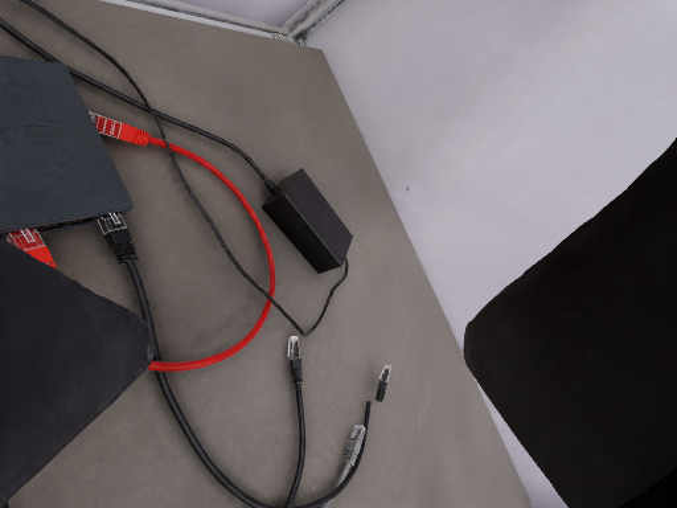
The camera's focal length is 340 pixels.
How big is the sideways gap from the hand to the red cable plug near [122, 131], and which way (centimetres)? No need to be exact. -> Left by 15 centimetres
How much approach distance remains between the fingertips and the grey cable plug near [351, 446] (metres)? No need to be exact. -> 0.22 metres
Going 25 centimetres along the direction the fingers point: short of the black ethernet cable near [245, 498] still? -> No
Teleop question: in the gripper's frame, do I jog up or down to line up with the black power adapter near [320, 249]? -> Down
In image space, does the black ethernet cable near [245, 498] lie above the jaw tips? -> No
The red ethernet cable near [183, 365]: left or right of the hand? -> Left
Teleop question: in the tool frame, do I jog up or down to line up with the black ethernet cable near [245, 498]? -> Down
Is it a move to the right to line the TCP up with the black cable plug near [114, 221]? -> No
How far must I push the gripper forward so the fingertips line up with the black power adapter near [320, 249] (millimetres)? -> 287 millimetres
